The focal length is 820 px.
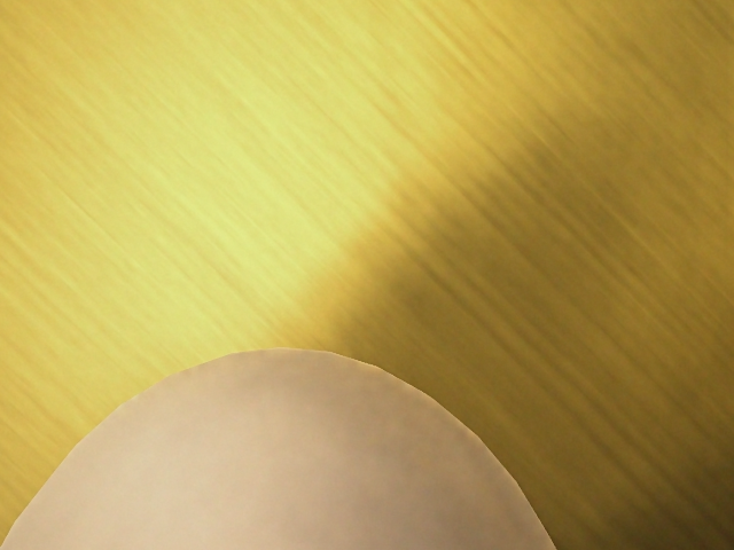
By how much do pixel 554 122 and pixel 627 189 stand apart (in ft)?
0.073

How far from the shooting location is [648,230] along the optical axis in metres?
0.185

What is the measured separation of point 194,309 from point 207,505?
0.420 feet

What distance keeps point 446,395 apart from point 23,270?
0.099 metres

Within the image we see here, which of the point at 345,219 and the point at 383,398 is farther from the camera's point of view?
the point at 345,219

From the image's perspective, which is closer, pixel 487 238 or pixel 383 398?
pixel 383 398

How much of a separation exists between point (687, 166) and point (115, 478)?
0.506 ft

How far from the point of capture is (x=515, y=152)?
0.599ft

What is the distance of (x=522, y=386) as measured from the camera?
7.41 inches

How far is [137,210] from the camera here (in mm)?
183

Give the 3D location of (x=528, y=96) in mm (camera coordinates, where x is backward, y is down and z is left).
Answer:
(-181, -39, -35)

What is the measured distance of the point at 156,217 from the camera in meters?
0.183

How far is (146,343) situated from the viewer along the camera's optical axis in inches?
7.34

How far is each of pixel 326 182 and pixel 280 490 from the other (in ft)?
0.416

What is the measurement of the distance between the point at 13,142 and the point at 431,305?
9.9 cm

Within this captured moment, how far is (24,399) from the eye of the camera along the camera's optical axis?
0.615ft

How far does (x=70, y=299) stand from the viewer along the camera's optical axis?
18.5 centimetres

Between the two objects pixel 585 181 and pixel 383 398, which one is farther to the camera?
pixel 585 181

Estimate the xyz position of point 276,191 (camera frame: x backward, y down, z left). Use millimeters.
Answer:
(-183, -18, 20)

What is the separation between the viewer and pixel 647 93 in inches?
7.14

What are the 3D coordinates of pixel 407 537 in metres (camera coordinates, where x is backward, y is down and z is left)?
(-0.062, 0.020, -0.003)
